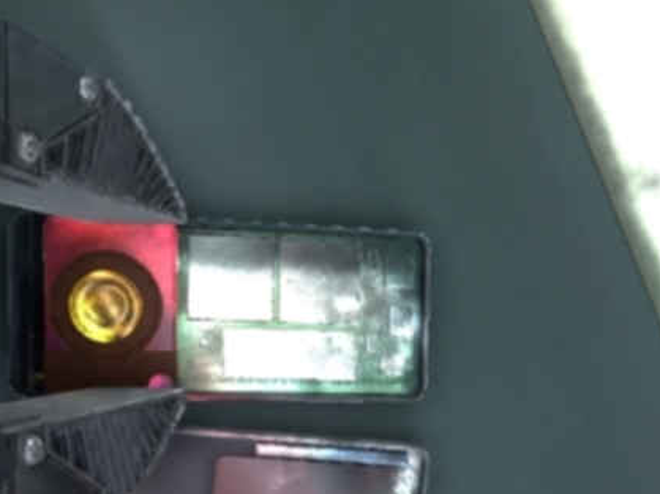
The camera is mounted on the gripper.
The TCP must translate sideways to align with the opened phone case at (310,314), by 40 mm to the right.
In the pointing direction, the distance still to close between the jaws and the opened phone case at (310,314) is 19 mm.
